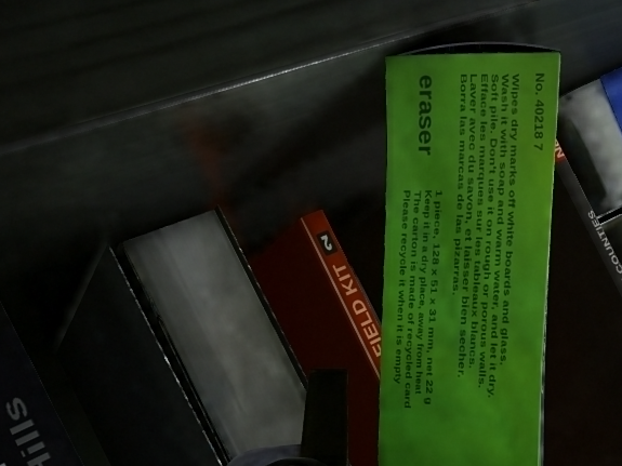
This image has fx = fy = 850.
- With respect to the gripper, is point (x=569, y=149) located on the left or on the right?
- right
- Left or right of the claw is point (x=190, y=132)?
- left
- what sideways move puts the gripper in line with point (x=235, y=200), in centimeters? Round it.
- left: 7 centimeters
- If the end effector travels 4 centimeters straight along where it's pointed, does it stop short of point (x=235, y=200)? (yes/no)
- yes
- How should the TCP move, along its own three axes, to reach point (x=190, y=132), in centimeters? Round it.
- left: 6 centimeters; up: 5 centimeters; forward: 1 centimeter
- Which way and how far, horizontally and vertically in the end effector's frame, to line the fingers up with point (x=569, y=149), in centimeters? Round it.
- right: 5 centimeters; up: 2 centimeters
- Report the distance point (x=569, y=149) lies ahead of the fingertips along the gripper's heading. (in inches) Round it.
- ~7 inches
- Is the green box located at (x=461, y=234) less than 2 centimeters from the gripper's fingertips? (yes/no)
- no
